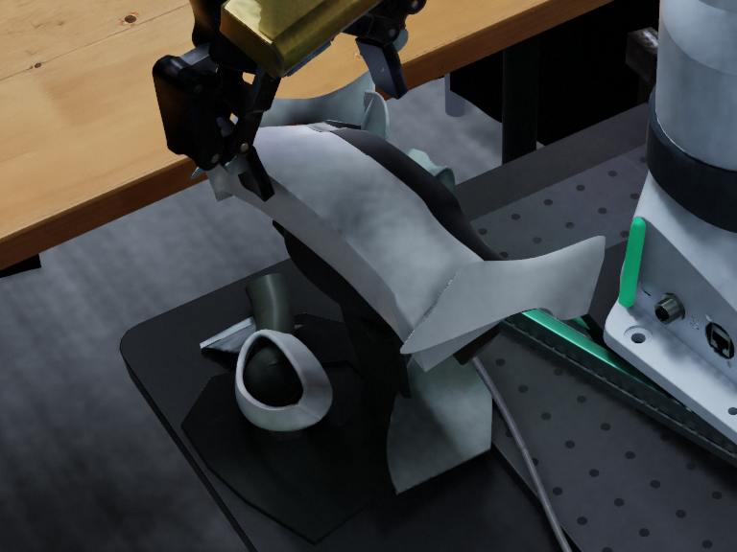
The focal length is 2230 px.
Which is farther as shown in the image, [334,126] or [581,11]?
[581,11]

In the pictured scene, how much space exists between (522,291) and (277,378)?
0.222m

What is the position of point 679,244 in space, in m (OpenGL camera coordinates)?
(0.175, 0.017, -1.250)

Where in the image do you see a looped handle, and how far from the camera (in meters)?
[267, 389], 1.342 meters

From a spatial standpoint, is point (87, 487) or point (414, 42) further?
point (87, 487)

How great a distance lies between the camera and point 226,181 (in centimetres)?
121.9

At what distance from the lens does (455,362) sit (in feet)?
4.383

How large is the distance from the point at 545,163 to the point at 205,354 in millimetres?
276

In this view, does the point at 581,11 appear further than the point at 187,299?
No

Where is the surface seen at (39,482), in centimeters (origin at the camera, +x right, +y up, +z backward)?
(-35.5, -22.4, -241.1)

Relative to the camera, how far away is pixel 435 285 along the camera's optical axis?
1.146 metres

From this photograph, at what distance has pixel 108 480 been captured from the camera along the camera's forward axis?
2.409m

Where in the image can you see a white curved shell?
(328, 172)

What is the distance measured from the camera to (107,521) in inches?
93.29

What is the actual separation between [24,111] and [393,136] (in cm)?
128.3

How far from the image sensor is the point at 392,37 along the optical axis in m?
1.143

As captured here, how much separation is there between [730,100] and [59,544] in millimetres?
1337

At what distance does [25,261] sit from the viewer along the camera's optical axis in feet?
8.599

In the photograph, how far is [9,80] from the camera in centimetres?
155.3
